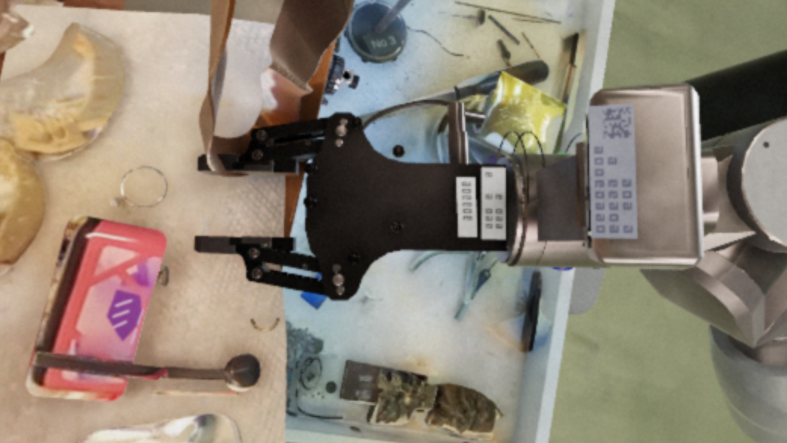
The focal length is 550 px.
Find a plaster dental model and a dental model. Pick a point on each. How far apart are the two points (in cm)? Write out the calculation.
Plaster dental model: pixel (20, 218), depth ≈ 26.3 cm
Dental model: pixel (32, 106), depth ≈ 26.5 cm
Offset across the image ≈ 5.4 cm
Depth offset = 26.5 − 26.3 = 0.2 cm
Total distance = √(offset across the image² + depth offset²) = √(5.4² + 0.2²) = 5.4 cm
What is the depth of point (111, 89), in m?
0.28
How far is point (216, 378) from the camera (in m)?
0.28
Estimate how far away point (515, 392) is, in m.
0.65
